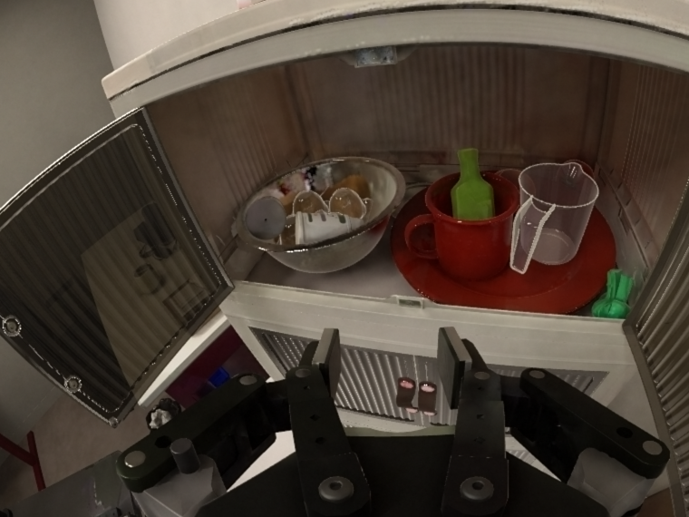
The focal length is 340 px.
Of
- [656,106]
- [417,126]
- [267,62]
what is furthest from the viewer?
[417,126]

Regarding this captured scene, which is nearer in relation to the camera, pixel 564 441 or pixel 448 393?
pixel 564 441

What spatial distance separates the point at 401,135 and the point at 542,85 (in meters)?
0.214

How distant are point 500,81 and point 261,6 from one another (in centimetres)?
34.2

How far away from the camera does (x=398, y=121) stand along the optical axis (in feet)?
1.506

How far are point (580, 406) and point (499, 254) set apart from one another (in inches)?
9.89

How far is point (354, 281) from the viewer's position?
1.241 ft

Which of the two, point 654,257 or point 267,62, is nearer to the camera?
point 267,62

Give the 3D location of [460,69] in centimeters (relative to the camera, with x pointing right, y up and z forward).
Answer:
(14.3, 24.5, 37.6)

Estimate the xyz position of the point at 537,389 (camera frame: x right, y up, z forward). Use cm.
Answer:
(5.7, -4.0, 8.6)

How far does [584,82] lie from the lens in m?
0.318

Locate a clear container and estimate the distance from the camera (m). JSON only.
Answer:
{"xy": [540, 216], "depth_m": 0.269}

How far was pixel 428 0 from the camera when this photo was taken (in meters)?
0.118

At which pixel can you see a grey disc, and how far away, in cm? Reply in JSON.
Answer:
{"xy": [269, 211], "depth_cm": 35.7}

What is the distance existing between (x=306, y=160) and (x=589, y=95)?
0.432 m

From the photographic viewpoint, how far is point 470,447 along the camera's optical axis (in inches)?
2.51

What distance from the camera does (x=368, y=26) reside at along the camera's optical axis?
13.7 cm

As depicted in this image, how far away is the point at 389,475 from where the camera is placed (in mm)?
62

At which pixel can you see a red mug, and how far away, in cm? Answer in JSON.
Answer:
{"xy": [489, 245], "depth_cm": 29.3}

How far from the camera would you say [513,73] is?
35.2 centimetres
